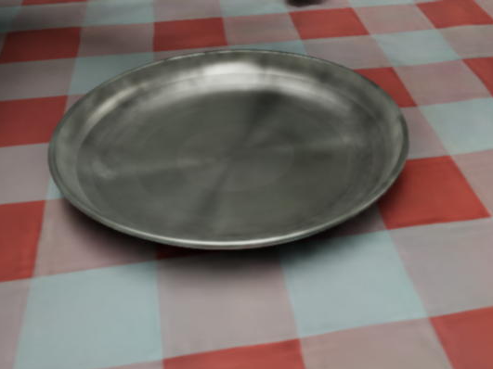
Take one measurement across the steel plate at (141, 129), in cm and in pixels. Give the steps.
Real span ≈ 13.8 cm
Opposite edges: (48, 149), (408, 149)
Span in pixels = 408 − 48 = 360 px
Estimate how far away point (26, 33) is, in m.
0.35
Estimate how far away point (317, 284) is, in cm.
20.0
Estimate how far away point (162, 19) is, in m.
0.36
